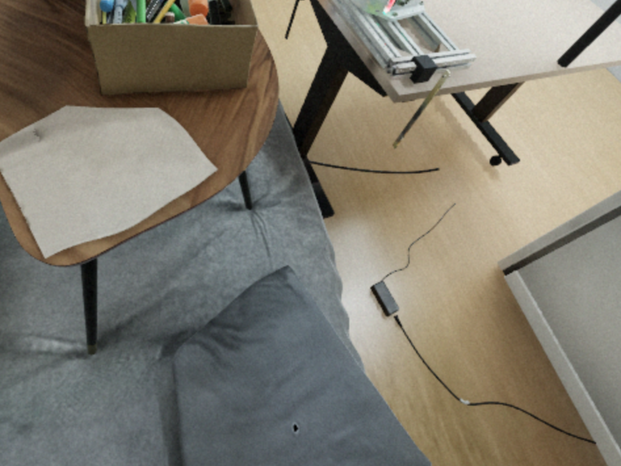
Question: Compute the norm of the vector from the flat sheet at pixel 125,177 to the spot at 215,41.
1. 20.0 centimeters
2. 52.7 centimeters
3. 32.5 centimeters
Answer: 1

Question: How much distance separates the camera from the spot at 391,314?
1. 151.7 centimeters
2. 705.4 centimeters
3. 70.4 centimeters
4. 327.1 centimeters
Answer: 1

Question: Tell me how far it is between the spot at 26,318 and the spot at 391,314.
1. 35.5 centimeters
2. 20.2 centimeters
3. 62.5 centimeters
4. 109.8 centimeters
Answer: 4

Question: I'm trying to tell which is farther from the camera, the spot at 254,229 or the flat sheet at pixel 125,177.
1. the spot at 254,229
2. the flat sheet at pixel 125,177
Answer: 1

Question: Does the spot at 215,41 fall at a range of less than 90 centimeters from the camera?
1. Yes
2. No
Answer: 1

Question: How far is the spot at 305,145 from me, looking through this camera?
1. 14.8 centimeters
2. 31.6 centimeters
3. 67.6 centimeters
4. 144.5 centimeters
Answer: 4

Question: The spot at 26,318 and the spot at 332,85: which one is nearer to the camera?
1. the spot at 332,85
2. the spot at 26,318
Answer: 2

Question: how about the spot at 120,437, is it farther than 31 centimeters from the camera
1. No
2. Yes
Answer: 2

